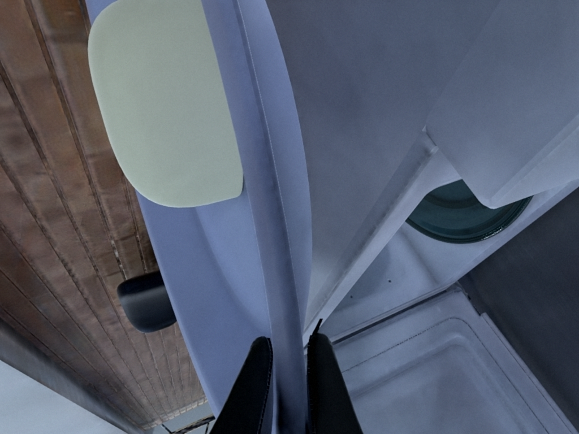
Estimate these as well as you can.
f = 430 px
> Which is nearer to us in this shot, the spot at x=388, y=129 or the spot at x=516, y=256?
The spot at x=388, y=129.
> Which is nearer to us in this shot, the spot at x=521, y=214 or the spot at x=134, y=168?
The spot at x=134, y=168.
> Which is nearer to us in this shot, the spot at x=332, y=375 or the spot at x=458, y=265?
The spot at x=332, y=375.
> Could you tell me how far apart the spot at x=388, y=129 and the spot at x=332, y=375 really are?
Approx. 9.6cm.
> In this picture, how far from the camera is the spot at x=482, y=328?
Approx. 47.3cm.
